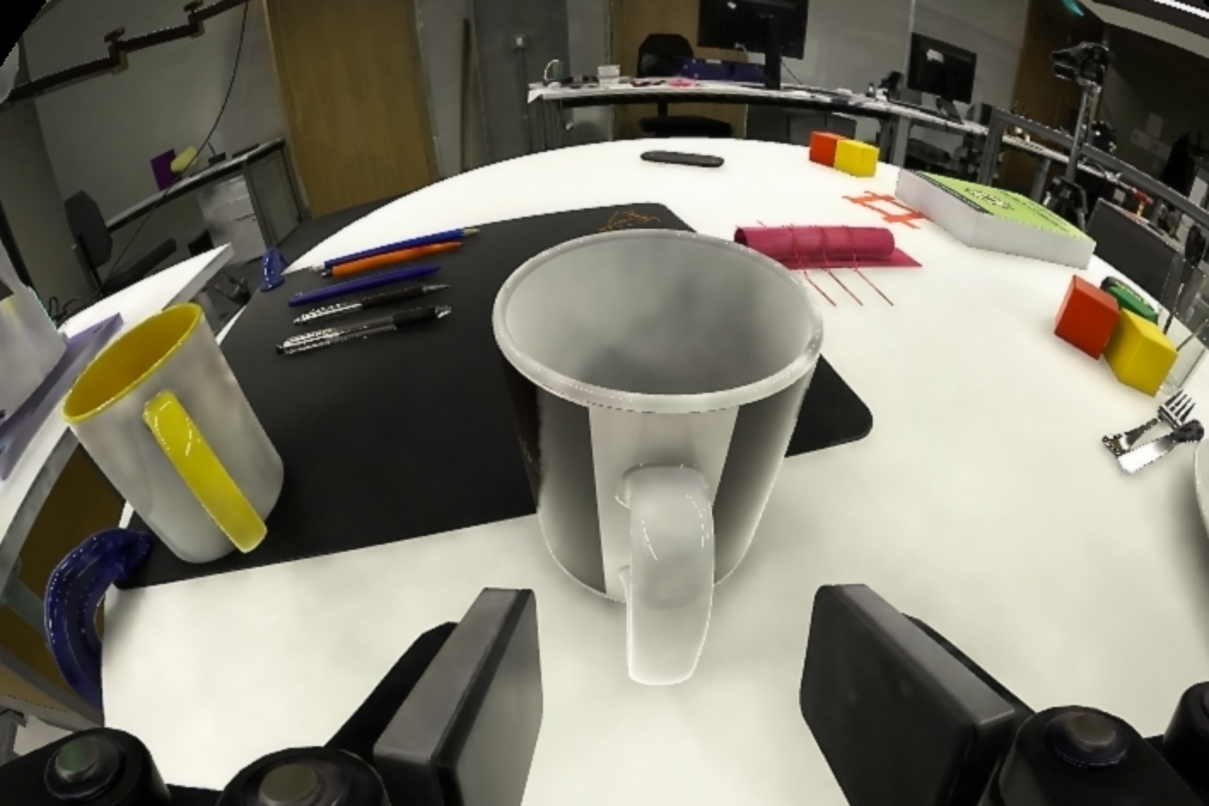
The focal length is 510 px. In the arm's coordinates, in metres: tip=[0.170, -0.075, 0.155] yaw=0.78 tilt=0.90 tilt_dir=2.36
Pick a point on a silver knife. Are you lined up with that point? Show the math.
Silver knife: pixel (1131, 467)
Going straight down, the gripper lands at: (654, 759)
Error right in the image ~ 0.315 m
Error up in the image ~ 0.111 m
Image right, in the arm's axes = (cos(yaw), sin(yaw)) = (cos(0.78), sin(0.78)) = (0.711, 0.703)
Image up, in the arm's axes = (-sin(yaw), cos(yaw)) = (-0.703, 0.711)
Move = error right * image right + error up * image up = 0.315 * (0.711, 0.703) + 0.111 * (-0.703, 0.711) = (0.146, 0.300) m
New position = tip + move = (0.170, -0.075) + (0.146, 0.300) = (0.316, 0.225) m
Length of the move = sqrt(0.146**2 + 0.300**2) = 0.334 m
Lined up (within 0.02 m)? 0.334 >= 0.02, so no
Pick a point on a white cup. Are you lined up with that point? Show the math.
White cup: pixel (195, 478)
Going straight down, the gripper lands at: (654, 759)
Error right in the image ~ -0.157 m
Error up in the image ~ 0.058 m
Image right, in the arm's axes = (cos(yaw), sin(yaw)) = (cos(0.78), sin(0.78)) = (0.711, 0.703)
Image up, in the arm's axes = (-sin(yaw), cos(yaw)) = (-0.703, 0.711)
Move = error right * image right + error up * image up = -0.157 * (0.711, 0.703) + 0.058 * (-0.703, 0.711) = (-0.152, -0.069) m
New position = tip + move = (0.170, -0.075) + (-0.152, -0.069) = (0.018, -0.144) m
Length of the move = sqrt((-0.152)**2 + (-0.069)**2) = 0.167 m
Lined up (within 0.02 m)? 0.167 >= 0.02, so no
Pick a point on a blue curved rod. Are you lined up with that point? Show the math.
Blue curved rod: pixel (74, 578)
Going straight down, the gripper lands at: (654, 759)
Error right in the image ~ -0.274 m
Error up in the image ~ 0.023 m
Image right, in the arm's axes = (cos(yaw), sin(yaw)) = (cos(0.78), sin(0.78)) = (0.711, 0.703)
Image up, in the arm's axes = (-sin(yaw), cos(yaw)) = (-0.703, 0.711)
Move = error right * image right + error up * image up = -0.274 * (0.711, 0.703) + 0.023 * (-0.703, 0.711) = (-0.211, -0.176) m
New position = tip + move = (0.170, -0.075) + (-0.211, -0.176) = (-0.041, -0.251) m
Length of the move = sqrt((-0.211)**2 + (-0.176)**2) = 0.275 m
Lined up (within 0.02 m)? 0.275 >= 0.02, so no
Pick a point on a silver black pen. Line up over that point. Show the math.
Silver black pen: pixel (393, 297)
Going straight down, the gripper lands at: (654, 759)
Error right in the image ~ -0.180 m
Error up in the image ~ 0.290 m
Image right, in the arm's axes = (cos(yaw), sin(yaw)) = (cos(0.78), sin(0.78)) = (0.711, 0.703)
Image up, in the arm's axes = (-sin(yaw), cos(yaw)) = (-0.703, 0.711)
Move = error right * image right + error up * image up = -0.180 * (0.711, 0.703) + 0.290 * (-0.703, 0.711) = (-0.332, 0.080) m
New position = tip + move = (0.170, -0.075) + (-0.332, 0.080) = (-0.162, 0.005) m
Length of the move = sqrt((-0.332)**2 + 0.080**2) = 0.342 m
Already lined up (within 0.02 m)? 0.342 >= 0.02, so no
